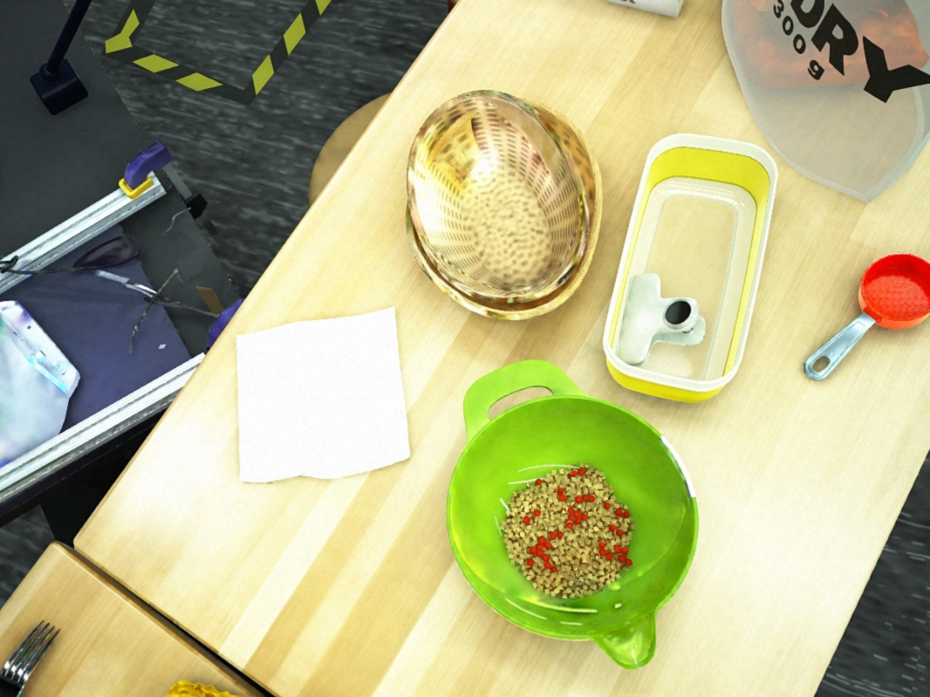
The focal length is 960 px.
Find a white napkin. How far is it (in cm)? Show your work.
Pixel: (305, 372)
Opposite edges: (238, 406), (402, 388)
Span in the image = sqrt((402 - 238)^2 + (406 - 388)^2) = 165 px
True span ≈ 15.6 cm
Depth = focal length * true span / span in the image = 960 * 15.6 / 165 = 90.8 cm
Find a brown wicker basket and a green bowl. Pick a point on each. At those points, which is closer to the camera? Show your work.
Brown wicker basket: at (482, 239), depth ≈ 91.0 cm
Green bowl: at (667, 557), depth ≈ 74.7 cm
Comparison: 74.7 < 91.0
Answer: green bowl
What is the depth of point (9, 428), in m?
1.057
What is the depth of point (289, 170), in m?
2.198
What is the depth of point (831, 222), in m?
0.873
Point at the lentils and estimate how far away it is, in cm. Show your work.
Pixel: (552, 536)
Opposite edges: (542, 480), (597, 593)
Span in the image = sqrt((597 - 542)^2 + (593 - 480)^2) = 126 px
True span ≈ 10.1 cm
Depth = focal length * true span / span in the image = 960 * 10.1 / 126 = 77.0 cm
